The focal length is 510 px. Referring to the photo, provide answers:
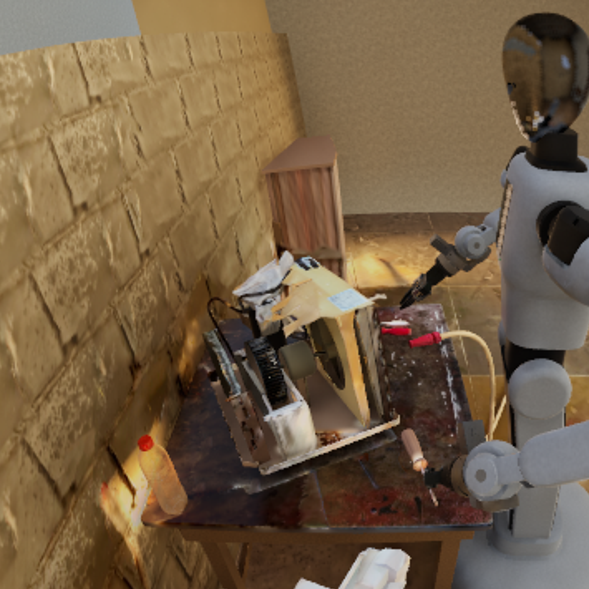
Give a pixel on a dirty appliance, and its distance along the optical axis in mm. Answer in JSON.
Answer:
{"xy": [286, 412], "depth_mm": 1039}

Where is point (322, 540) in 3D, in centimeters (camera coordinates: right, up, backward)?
(6.8, -52.5, -100.3)

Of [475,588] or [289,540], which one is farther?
[475,588]

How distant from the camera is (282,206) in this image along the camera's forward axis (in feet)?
8.357

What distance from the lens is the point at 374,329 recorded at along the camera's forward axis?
104.5cm

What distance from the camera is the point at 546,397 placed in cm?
96.9

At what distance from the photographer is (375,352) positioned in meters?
1.066

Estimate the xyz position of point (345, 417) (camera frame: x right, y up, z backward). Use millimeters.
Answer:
(125, -290, -1181)

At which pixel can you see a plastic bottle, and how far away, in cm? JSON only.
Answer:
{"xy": [156, 462], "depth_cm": 95.8}

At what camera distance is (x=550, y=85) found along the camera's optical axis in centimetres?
75.7

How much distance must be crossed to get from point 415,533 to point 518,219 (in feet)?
2.179

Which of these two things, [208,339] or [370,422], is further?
[208,339]

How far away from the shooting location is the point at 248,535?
102.0 centimetres

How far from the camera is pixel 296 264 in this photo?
133.9 cm

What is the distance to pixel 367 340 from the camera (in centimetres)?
105.4

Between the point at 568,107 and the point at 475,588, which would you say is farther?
the point at 475,588

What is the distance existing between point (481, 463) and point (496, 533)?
82.4 cm

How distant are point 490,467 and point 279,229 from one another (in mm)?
2061

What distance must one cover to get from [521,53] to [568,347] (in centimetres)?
58.1
